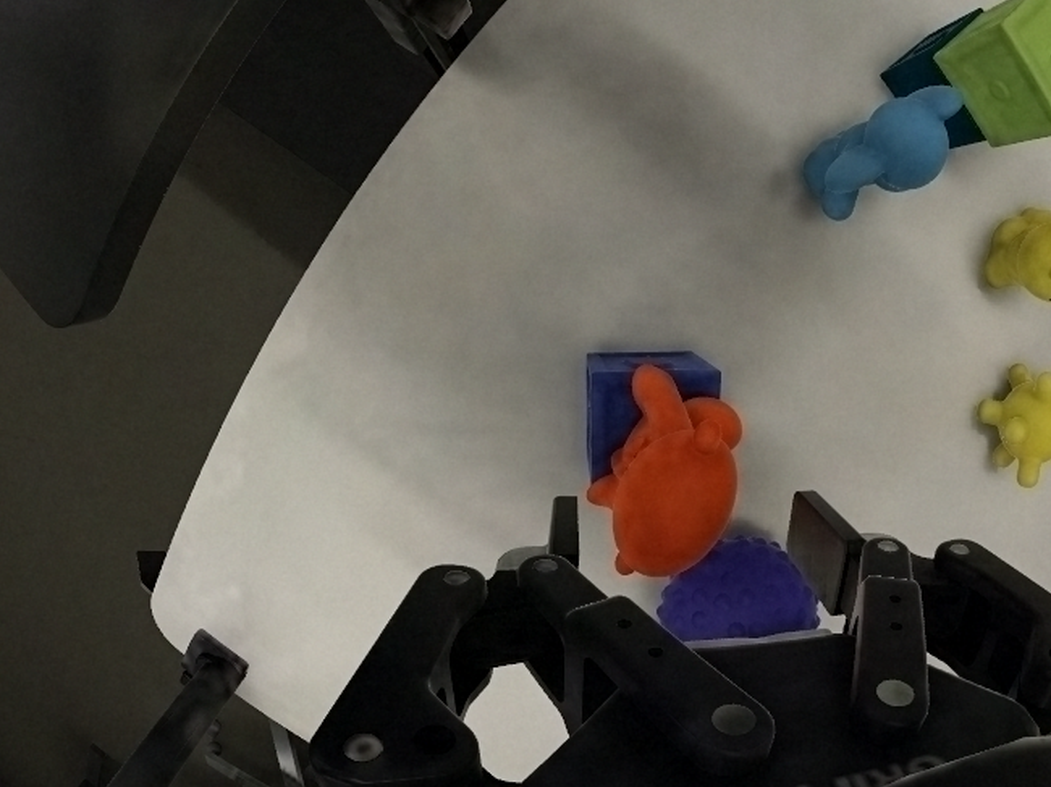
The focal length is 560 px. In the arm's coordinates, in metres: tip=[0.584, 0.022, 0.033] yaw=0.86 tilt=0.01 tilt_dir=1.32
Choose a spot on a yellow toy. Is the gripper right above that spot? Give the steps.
Yellow toy: at (1027, 244)
Going straight down, the gripper lands at: (650, 443)
Gap right in the image ≈ 0.201 m
Gap up in the image ≈ 0.096 m
Image right, in the arm's axes = (cos(yaw), sin(yaw)) = (cos(0.86), sin(0.86)) = (0.652, 0.758)
Image up, in the arm's axes = (-sin(yaw), cos(yaw)) = (-0.758, 0.652)
Move = gap right × image right + gap up × image up = 0.201 × (0.652, 0.758) + 0.096 × (-0.758, 0.652) = (0.058, 0.215) m
Target = tip + move = (0.584, 0.022) + (0.058, 0.215) = (0.642, 0.237) m
Distance to move = √(0.058² + 0.215²) = 0.223 m
Lined up (within 0.02 m)? 0.223 ≥ 0.02, so no
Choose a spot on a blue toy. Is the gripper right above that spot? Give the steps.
Blue toy: at (920, 154)
Going straight down, the gripper lands at: (650, 443)
Gap right in the image ≈ 0.102 m
Gap up in the image ≈ 0.124 m
Image right, in the arm's axes = (cos(yaw), sin(yaw)) = (cos(0.86), sin(0.86)) = (0.652, 0.758)
Image up, in the arm's axes = (-sin(yaw), cos(yaw)) = (-0.758, 0.652)
Move = gap right × image right + gap up × image up = 0.102 × (0.652, 0.758) + 0.124 × (-0.758, 0.652) = (-0.027, 0.158) m
Target = tip + move = (0.584, 0.022) + (-0.027, 0.158) = (0.557, 0.180) m
Distance to move = √((-0.027)² + 0.158²) = 0.160 m
Lined up (within 0.02 m)? 0.160 ≥ 0.02, so no
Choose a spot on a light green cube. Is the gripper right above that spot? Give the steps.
Light green cube: at (1024, 55)
Going straight down, the gripper lands at: (650, 443)
Gap right in the image ≈ 0.149 m
Gap up in the image ≈ 0.170 m
Image right, in the arm's axes = (cos(yaw), sin(yaw)) = (cos(0.86), sin(0.86)) = (0.652, 0.758)
Image up, in the arm's axes = (-sin(yaw), cos(yaw)) = (-0.758, 0.652)
Move = gap right × image right + gap up × image up = 0.149 × (0.652, 0.758) + 0.170 × (-0.758, 0.652) = (-0.032, 0.224) m
Target = tip + move = (0.584, 0.022) + (-0.032, 0.224) = (0.552, 0.246) m
Distance to move = √((-0.032)² + 0.224²) = 0.226 m
Lined up (within 0.02 m)? 0.226 ≥ 0.02, so no
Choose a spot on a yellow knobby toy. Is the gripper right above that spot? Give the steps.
Yellow knobby toy: at (1029, 416)
Going straight down, the gripper lands at: (650, 443)
Gap right in the image ≈ 0.230 m
Gap up in the image ≈ 0.003 m
Image right, in the arm's axes = (cos(yaw), sin(yaw)) = (cos(0.86), sin(0.86)) = (0.652, 0.758)
Image up, in the arm's axes = (-sin(yaw), cos(yaw)) = (-0.758, 0.652)
Move = gap right × image right + gap up × image up = 0.230 × (0.652, 0.758) + 0.003 × (-0.758, 0.652) = (0.148, 0.176) m
Target = tip + move = (0.584, 0.022) + (0.148, 0.176) = (0.732, 0.198) m
Distance to move = √(0.148² + 0.176²) = 0.230 m
Lined up (within 0.02 m)? 0.230 ≥ 0.02, so no
